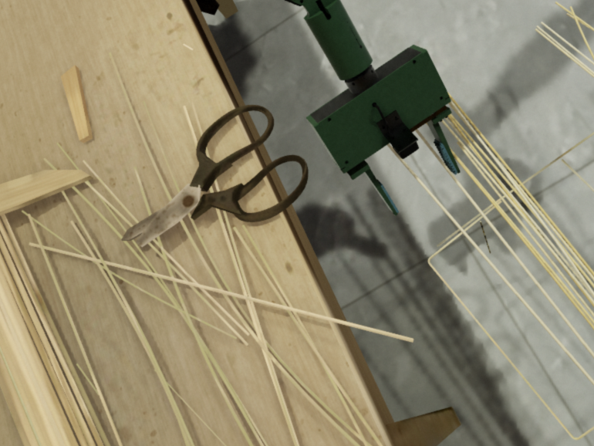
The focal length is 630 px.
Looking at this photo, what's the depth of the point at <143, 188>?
25.0 inches

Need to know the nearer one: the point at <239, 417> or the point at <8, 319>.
the point at <239, 417>

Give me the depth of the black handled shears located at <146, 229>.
23.4 inches

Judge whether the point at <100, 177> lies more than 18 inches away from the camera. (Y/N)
Y

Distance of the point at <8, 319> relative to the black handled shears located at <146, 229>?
6.6 inches

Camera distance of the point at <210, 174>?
23.4 inches

